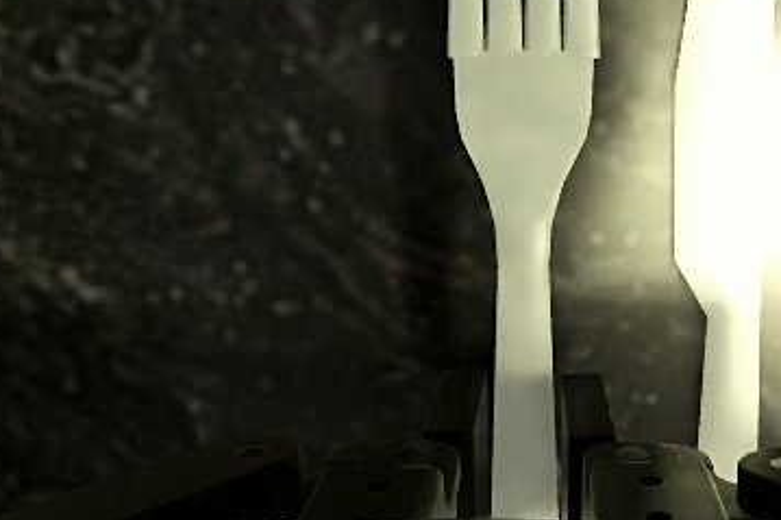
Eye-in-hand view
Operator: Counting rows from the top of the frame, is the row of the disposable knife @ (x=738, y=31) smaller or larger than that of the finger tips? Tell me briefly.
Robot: The row number is smaller for the disposable knife @ (x=738, y=31).
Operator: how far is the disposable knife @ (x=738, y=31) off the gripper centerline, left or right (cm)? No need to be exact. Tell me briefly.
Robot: Something like 4 cm right.
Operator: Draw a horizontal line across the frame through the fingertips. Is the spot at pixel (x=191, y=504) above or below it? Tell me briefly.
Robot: In the frame, the spot at pixel (x=191, y=504) is below the fingertips.
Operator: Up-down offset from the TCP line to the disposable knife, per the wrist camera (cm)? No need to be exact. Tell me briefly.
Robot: Just 6 cm up.
